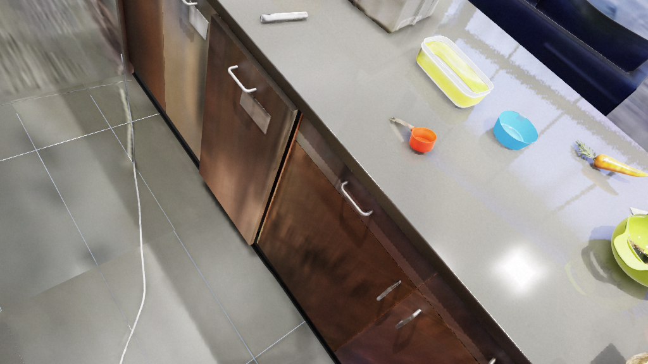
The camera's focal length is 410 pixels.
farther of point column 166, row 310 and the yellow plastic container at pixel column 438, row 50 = point column 166, row 310
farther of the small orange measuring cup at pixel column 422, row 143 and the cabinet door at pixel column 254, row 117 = cabinet door
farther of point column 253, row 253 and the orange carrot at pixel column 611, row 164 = point column 253, row 253
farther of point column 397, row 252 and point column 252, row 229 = point column 252, row 229
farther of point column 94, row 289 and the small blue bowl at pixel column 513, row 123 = point column 94, row 289
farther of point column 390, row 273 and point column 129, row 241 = point column 129, row 241
